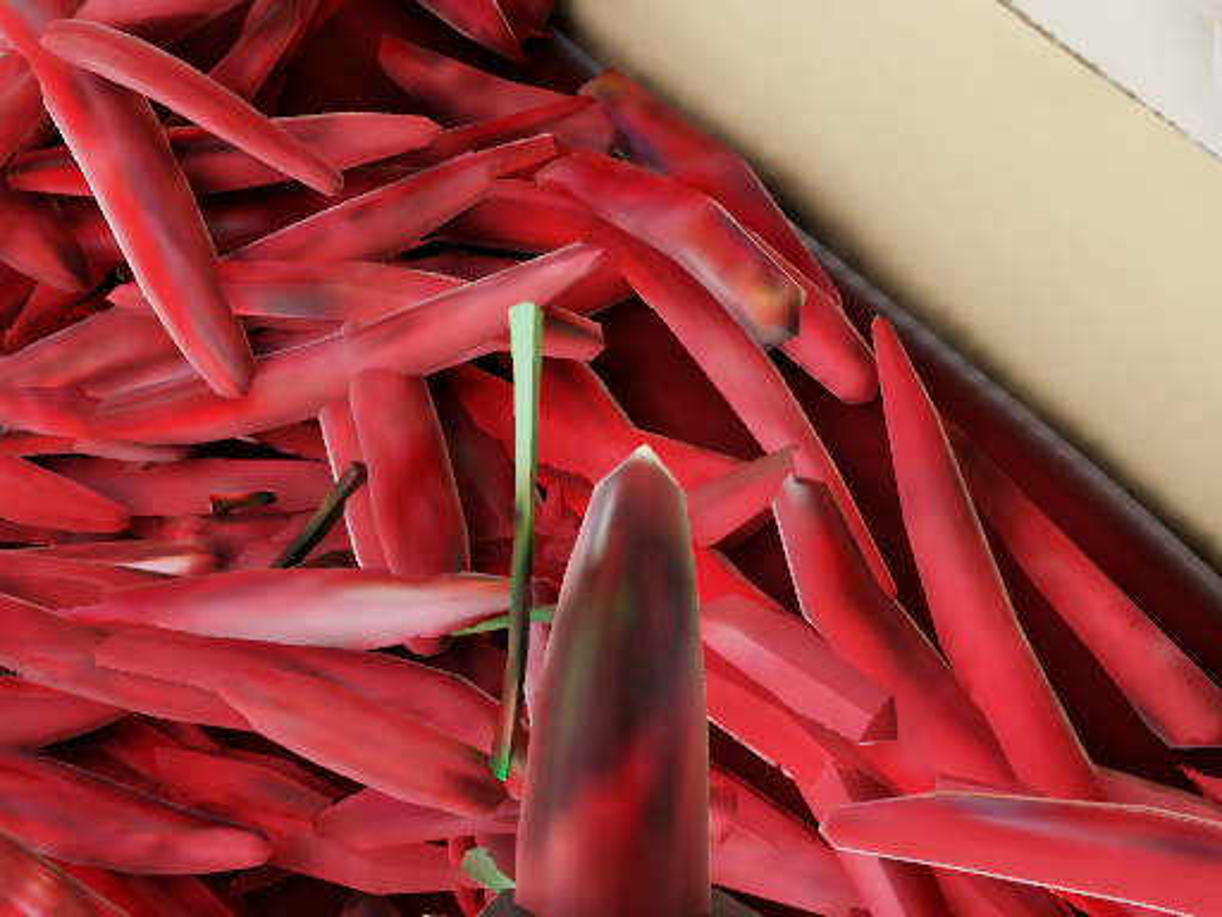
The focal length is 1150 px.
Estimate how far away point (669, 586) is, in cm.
9.9
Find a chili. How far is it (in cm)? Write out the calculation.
Location: (621, 677)
Opposite edges: (529, 736), (708, 736)
Size in the image = 708 - 529 = 179 px
True size ~ 1.5 cm
Distance from the camera = focal length * true size / size in the image = 1150 * 1.5 / 179 = 9.6 cm
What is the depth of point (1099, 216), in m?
0.155
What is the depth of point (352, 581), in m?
0.209
